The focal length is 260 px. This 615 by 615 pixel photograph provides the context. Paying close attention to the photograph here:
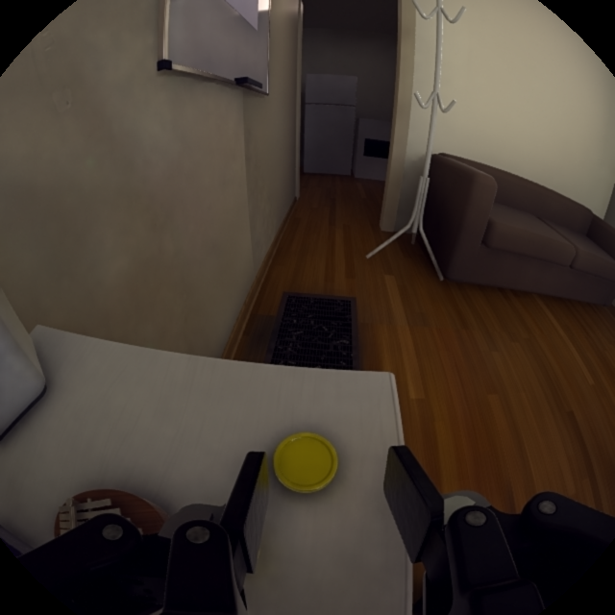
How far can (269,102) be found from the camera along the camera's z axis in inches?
43.20

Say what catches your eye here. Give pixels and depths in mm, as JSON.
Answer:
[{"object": "yellow disc", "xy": [310, 453], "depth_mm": 119}]

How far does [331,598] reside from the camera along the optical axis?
0.064 meters

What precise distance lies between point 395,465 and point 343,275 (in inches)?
54.99

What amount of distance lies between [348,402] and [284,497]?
0.067m

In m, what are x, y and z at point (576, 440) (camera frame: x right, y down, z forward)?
(1.121, 0.555, 0.587)

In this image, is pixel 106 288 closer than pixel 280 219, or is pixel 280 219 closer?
pixel 106 288

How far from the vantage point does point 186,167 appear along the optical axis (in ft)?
1.757

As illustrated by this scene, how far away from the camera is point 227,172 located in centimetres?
78.2

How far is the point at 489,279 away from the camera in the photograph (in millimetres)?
1274

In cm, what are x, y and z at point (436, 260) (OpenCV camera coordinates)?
(76.1, -27.5, 141.7)

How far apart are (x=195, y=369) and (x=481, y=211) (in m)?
1.357

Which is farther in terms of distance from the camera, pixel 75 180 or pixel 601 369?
pixel 601 369

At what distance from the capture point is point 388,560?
3.06 inches

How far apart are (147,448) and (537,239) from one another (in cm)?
169.4

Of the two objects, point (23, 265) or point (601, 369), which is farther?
point (601, 369)

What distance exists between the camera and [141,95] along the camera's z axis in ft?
1.001

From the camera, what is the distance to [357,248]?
66.95 inches
